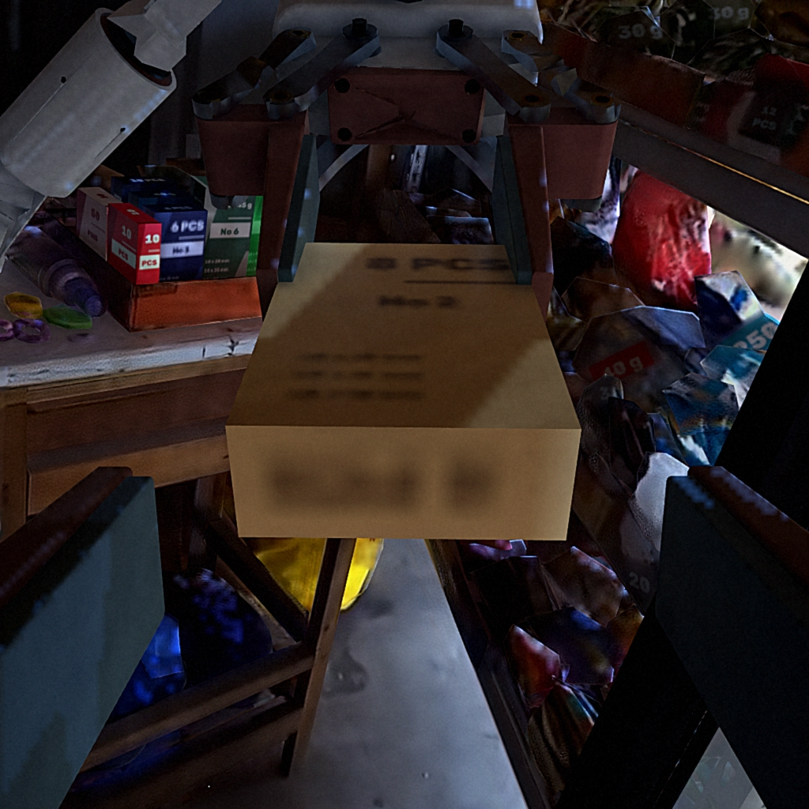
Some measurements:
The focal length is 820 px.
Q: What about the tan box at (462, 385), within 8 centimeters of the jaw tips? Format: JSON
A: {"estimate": true}
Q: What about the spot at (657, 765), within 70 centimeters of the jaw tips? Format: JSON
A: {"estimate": true}
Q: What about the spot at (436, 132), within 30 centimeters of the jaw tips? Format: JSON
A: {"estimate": true}
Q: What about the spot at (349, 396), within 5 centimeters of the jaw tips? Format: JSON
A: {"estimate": true}
